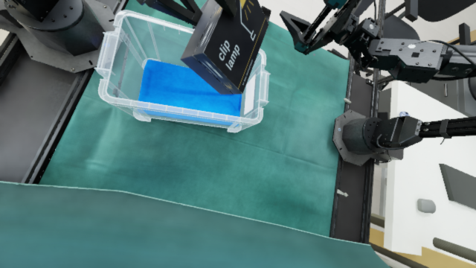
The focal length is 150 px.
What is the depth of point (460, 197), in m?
0.774
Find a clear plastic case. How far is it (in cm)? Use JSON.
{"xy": [160, 39], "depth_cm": 34.8}
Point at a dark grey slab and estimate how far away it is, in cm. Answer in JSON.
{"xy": [456, 187], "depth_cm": 77.7}
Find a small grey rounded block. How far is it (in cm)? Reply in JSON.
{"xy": [431, 208], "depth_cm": 67.7}
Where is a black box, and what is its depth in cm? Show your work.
Pixel: (239, 36)
Opposite edges: (194, 30), (257, 54)
Apparent size = sqrt((257 - 194)^2 + (54 - 30)^2) = 67 px
Actual size: about 10.4 cm
Distance = focal length * actual size / apparent size = 150 * 10.4 / 67 = 23.3 cm
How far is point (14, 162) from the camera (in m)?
0.342
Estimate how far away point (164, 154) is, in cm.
42.6
